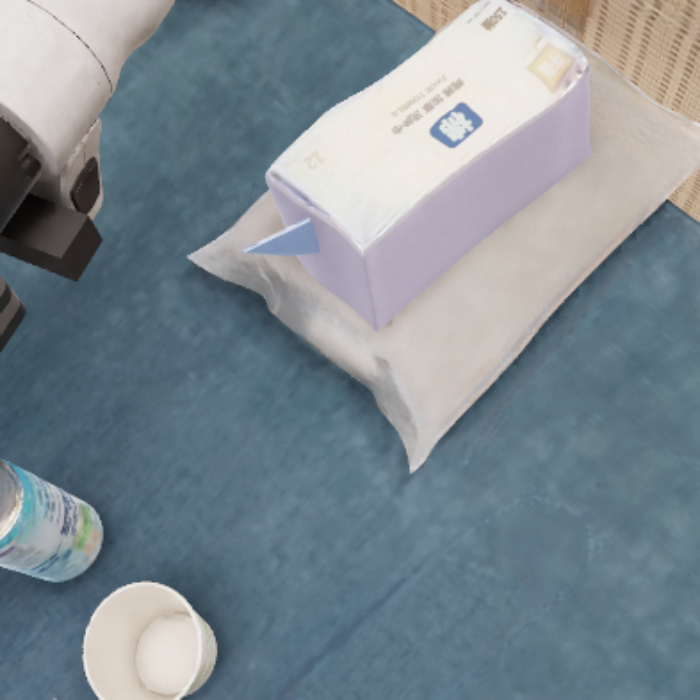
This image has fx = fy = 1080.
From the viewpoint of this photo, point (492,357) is 741 mm away.
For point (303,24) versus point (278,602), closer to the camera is point (278,602).
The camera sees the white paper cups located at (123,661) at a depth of 721 mm.
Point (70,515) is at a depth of 706 mm.
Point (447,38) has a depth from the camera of 713 mm.
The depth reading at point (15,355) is 821 mm.
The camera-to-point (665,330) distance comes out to 769 mm.
